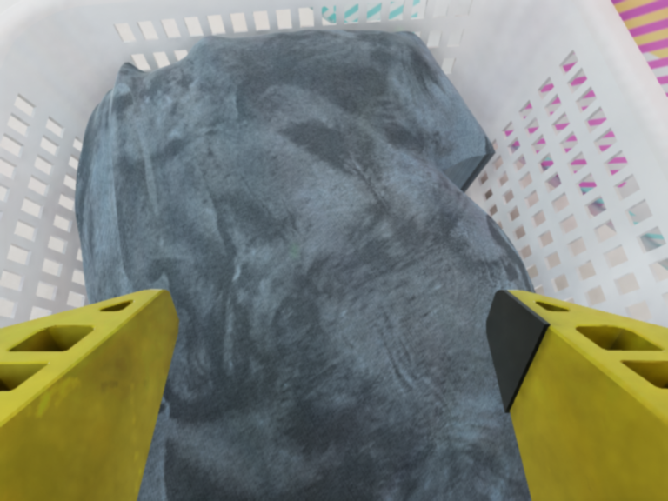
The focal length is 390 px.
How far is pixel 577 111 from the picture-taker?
166mm

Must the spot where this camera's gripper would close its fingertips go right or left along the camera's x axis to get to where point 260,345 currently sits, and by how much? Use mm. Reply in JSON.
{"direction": "left", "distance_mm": 24}

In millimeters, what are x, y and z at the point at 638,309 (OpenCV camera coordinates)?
(168, 32, 217)

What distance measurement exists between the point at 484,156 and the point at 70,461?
7.78 inches

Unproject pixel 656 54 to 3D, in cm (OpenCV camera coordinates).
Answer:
(15.6, -9.5, 19.0)

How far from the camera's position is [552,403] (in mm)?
75

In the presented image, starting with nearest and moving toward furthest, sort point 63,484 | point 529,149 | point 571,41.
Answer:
point 63,484, point 571,41, point 529,149

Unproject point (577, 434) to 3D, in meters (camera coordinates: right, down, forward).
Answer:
(0.042, 0.032, 0.068)

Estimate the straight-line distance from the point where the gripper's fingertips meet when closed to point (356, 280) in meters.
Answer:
0.038

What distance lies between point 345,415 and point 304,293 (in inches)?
1.63

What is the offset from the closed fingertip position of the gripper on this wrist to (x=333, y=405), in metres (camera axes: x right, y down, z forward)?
(0.000, 0.035, 0.024)

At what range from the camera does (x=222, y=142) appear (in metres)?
0.151

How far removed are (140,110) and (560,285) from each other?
0.230 m

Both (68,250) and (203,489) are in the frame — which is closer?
(203,489)

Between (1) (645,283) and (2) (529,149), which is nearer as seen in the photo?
(1) (645,283)

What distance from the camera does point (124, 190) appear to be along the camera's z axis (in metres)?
0.145

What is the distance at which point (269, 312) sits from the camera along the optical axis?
5.23 inches

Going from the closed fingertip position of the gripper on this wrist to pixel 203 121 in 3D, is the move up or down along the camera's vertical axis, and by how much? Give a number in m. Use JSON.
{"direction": "up", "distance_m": 0.065}

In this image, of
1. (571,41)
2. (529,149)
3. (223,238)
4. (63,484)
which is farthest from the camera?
(529,149)

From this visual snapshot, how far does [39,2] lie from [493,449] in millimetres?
253

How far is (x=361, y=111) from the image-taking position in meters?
0.165

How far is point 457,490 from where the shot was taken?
0.401 feet

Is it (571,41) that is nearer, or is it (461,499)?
(461,499)

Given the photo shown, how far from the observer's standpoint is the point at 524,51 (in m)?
0.193

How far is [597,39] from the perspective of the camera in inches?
6.21

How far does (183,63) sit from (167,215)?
0.259 ft

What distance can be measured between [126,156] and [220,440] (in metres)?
0.108
